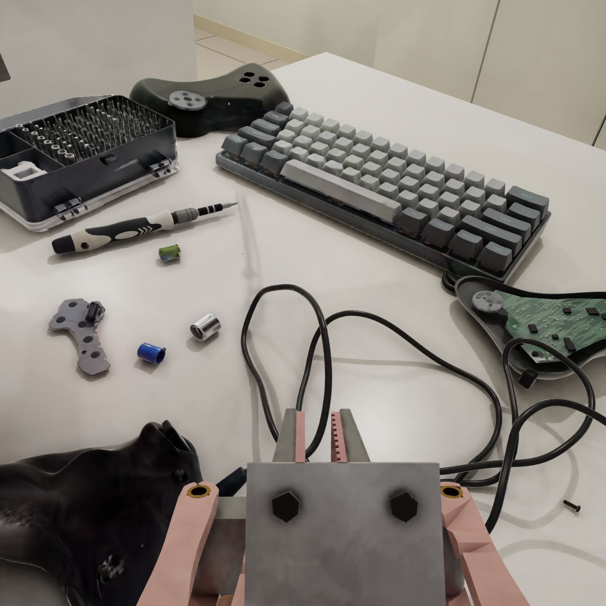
So which is further, the small silver cylinder at column 205, row 330 or the black screwdriver bit case?
Answer:
The black screwdriver bit case sits farther back.
Of the small grey disc at column 491, row 305 and the grey keyboard, which has the smaller depth?
Answer:
The small grey disc is closer.
Quick question, how long is the grey keyboard?
Answer:
Roughly 29.4 centimetres.
